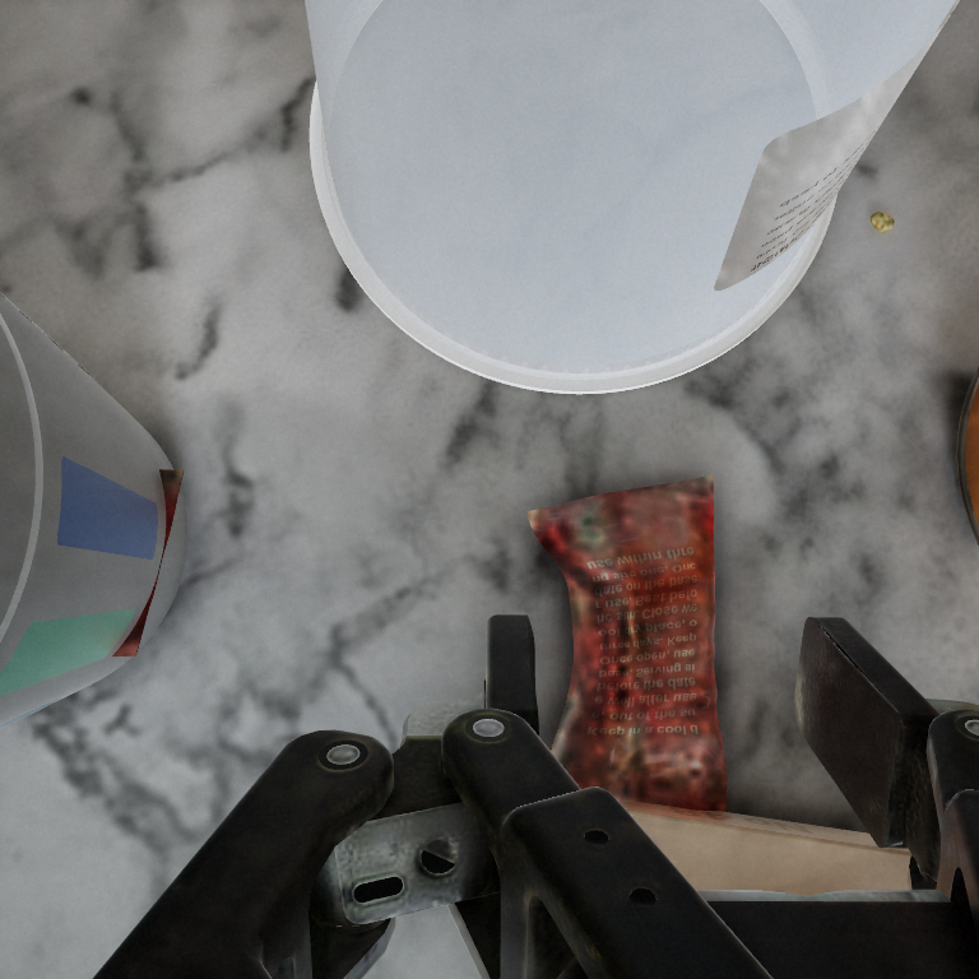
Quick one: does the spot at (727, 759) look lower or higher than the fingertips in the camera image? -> Lower
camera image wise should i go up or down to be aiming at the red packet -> Up
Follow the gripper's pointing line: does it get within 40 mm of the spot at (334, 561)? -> Nope
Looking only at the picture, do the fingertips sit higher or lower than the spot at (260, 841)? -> Higher
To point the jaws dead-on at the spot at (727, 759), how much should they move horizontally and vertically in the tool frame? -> Right: 17 mm, down: 27 mm
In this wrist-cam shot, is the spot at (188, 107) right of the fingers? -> Nope
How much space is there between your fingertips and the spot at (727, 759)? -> 33 mm
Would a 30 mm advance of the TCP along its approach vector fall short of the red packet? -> Nope
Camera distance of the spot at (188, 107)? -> 201 mm
